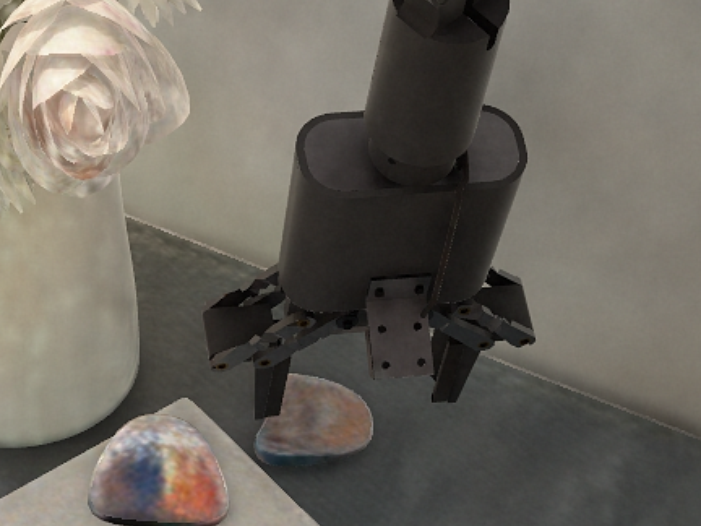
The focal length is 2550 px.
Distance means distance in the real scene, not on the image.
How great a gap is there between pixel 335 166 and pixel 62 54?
0.13m

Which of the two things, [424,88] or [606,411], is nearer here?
[424,88]

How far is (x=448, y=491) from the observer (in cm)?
124.4

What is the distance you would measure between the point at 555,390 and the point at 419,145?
30.2cm

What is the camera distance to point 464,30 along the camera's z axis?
982mm

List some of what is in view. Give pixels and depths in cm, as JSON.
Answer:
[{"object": "colourful rounded ornament", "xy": [171, 465], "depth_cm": 111.5}, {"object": "flat pinkish ornament", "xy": [313, 411], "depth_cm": 126.2}]

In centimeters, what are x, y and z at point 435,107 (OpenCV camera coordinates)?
(3.4, -6.1, 101.1)

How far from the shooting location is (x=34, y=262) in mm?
1148

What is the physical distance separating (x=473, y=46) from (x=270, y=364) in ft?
0.80

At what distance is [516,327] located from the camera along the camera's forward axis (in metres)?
1.18

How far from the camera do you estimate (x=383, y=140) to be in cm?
104.0

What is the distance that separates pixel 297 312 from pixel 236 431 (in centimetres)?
12.6

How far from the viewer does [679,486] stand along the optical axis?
127.0cm

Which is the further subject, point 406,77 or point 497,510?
point 497,510

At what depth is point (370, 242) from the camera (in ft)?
3.57

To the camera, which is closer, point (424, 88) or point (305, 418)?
point (424, 88)

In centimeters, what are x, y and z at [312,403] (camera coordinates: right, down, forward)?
(-1.9, 7.0, 126.5)

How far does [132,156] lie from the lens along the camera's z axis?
3.349ft
